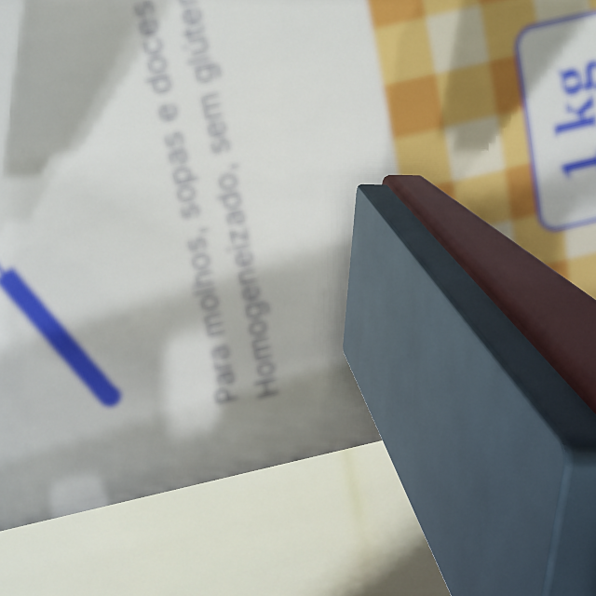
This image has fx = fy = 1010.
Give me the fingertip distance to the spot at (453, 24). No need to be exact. Approx. 5 centimetres.
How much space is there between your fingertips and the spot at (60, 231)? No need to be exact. Approx. 2 centimetres.
